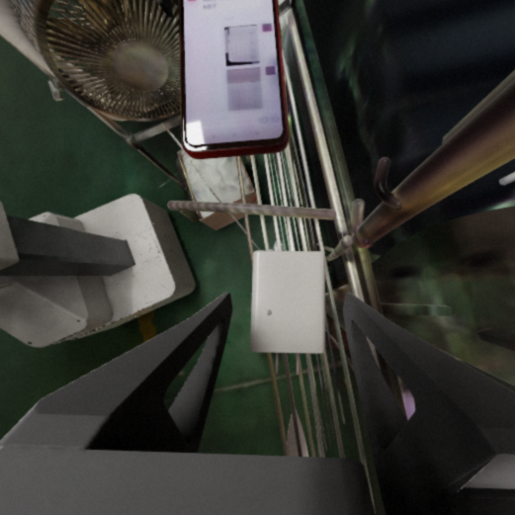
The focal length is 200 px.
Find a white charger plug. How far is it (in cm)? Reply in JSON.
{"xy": [297, 316], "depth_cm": 11.2}
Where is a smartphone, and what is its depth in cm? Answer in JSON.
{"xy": [229, 53], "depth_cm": 14.9}
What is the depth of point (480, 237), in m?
1.087
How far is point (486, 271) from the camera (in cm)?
106.6
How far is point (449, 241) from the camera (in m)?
1.085
